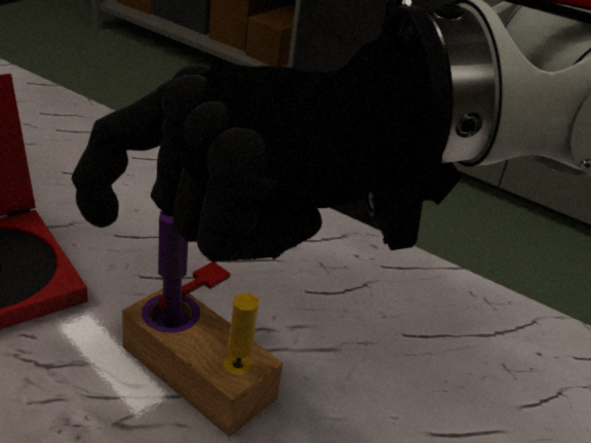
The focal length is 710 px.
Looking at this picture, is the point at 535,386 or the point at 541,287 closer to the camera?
the point at 535,386

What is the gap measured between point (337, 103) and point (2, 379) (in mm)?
396

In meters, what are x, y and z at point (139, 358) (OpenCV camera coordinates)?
(-0.131, 0.115, 0.599)

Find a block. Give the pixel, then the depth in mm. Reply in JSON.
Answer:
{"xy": [204, 350], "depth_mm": 561}

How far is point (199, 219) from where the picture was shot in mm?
337

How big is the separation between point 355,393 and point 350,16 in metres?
0.496

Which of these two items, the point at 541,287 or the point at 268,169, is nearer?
the point at 268,169

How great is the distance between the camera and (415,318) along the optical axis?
0.690m

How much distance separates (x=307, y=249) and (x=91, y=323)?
0.783 feet

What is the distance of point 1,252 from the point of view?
0.675 meters

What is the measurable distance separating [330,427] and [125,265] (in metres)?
0.266

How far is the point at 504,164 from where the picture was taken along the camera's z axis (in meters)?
2.249

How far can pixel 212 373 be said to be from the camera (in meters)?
0.542

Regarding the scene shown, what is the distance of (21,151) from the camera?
2.299 feet

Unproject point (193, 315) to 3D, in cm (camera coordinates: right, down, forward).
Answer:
(-8.5, 7.8, 59.2)

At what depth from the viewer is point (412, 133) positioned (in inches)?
12.53

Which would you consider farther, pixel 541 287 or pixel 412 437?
pixel 541 287

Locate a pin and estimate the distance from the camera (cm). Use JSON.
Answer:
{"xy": [247, 321], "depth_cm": 51.2}

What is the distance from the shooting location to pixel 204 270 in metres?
0.612
